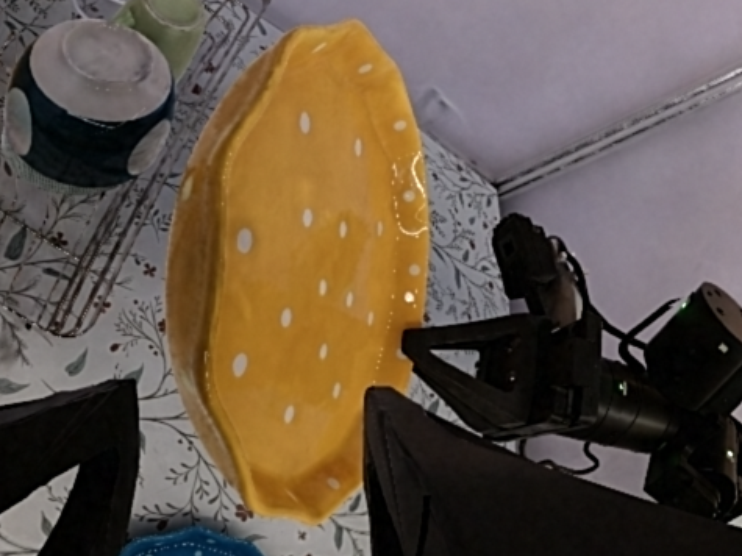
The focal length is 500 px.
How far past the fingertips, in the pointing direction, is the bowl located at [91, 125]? 0.180 m.
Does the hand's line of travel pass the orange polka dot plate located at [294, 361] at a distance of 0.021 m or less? No.
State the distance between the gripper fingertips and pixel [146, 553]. roughly 0.333 m
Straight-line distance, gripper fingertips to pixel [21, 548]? About 0.330 m straight-line.
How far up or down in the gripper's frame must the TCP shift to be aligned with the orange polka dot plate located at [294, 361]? You'd move 0.036 m down.
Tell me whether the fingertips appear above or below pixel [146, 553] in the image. In the image, the fingertips are above pixel [146, 553].
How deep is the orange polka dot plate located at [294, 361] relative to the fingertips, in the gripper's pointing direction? Looks like 0.088 m.
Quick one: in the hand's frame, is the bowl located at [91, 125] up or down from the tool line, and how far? Just 0.050 m up.
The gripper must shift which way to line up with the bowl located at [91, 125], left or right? Should be left.
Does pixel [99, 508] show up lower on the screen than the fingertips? Yes.
